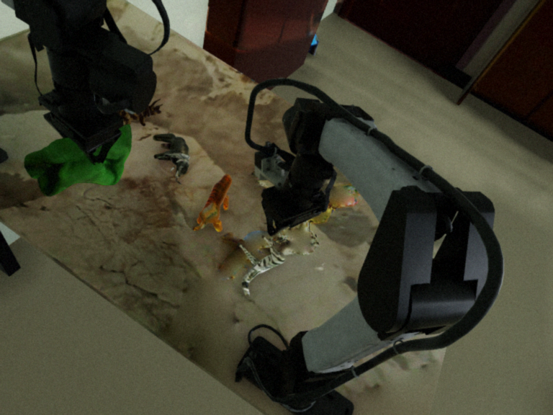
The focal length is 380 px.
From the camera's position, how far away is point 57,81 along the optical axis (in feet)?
1.576

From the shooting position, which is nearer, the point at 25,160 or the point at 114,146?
the point at 25,160

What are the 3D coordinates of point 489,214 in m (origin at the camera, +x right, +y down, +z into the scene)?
(0.181, 0.006, 0.326)

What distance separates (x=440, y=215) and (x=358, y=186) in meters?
0.111

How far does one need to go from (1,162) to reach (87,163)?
0.270m

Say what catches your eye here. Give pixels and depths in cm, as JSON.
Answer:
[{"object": "orange striped toy tiger", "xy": [210, 209], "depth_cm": 74.5}, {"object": "dark grey toy animal", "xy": [173, 144], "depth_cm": 83.2}]

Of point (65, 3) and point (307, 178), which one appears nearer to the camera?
point (65, 3)

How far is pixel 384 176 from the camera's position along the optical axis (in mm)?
364

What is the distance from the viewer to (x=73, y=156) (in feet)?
1.867

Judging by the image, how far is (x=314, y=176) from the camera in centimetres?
54.9

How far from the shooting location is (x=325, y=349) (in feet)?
1.581

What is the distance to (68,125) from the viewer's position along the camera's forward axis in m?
0.526

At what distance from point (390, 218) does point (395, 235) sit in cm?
1.5

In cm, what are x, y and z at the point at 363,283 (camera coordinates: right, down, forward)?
(8.1, 7.1, 35.8)

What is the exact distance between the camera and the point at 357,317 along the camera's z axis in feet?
1.324

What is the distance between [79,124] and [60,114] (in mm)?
30

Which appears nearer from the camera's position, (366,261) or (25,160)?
(366,261)

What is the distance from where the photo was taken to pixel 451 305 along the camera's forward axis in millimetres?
328
